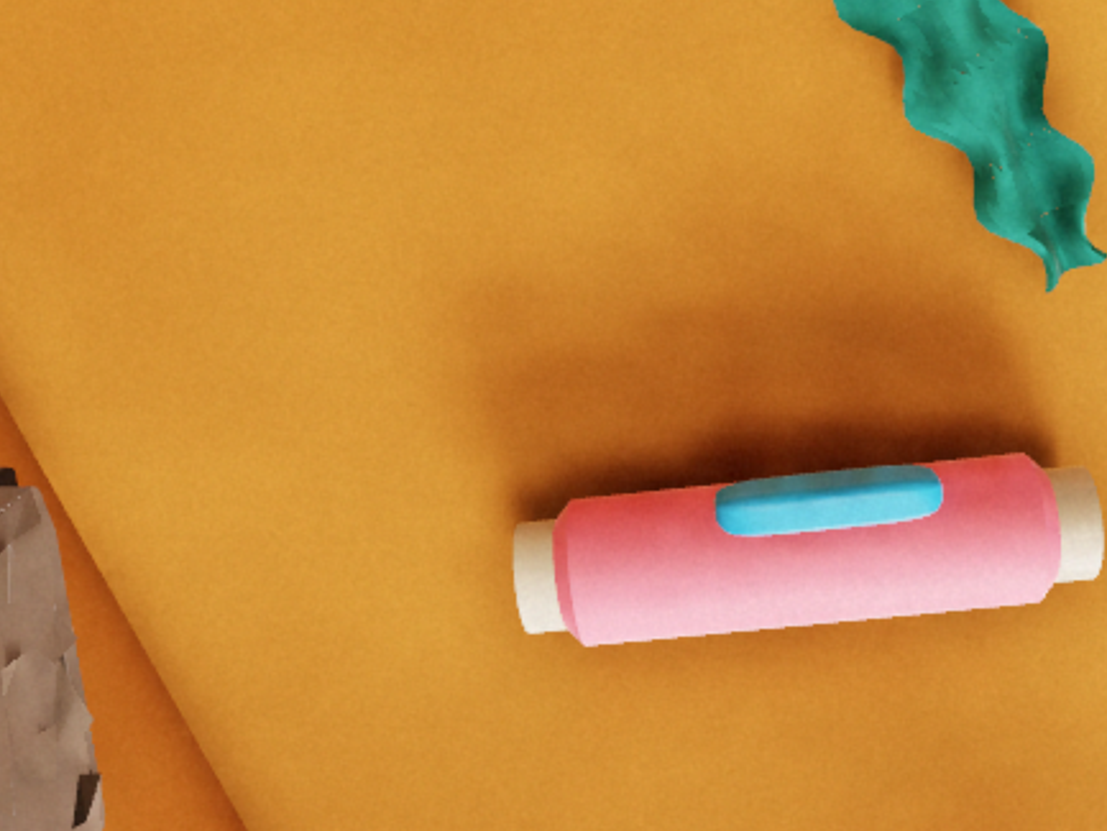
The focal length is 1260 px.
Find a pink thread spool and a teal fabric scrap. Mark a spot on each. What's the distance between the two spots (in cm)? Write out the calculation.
Pink thread spool: pixel (850, 553), depth ≈ 13.1 cm
Teal fabric scrap: pixel (934, 6), depth ≈ 12.3 cm
Difference in the image plane ≈ 5.4 cm
Depth difference = 13.1 − 12.3 = 0.8 cm
Total distance = √(difference in the image plane² + depth difference²) = √(5.4² + 0.8²) = 5.5 cm
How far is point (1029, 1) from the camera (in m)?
0.127
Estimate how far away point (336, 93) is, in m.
0.132
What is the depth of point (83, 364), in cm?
14.3
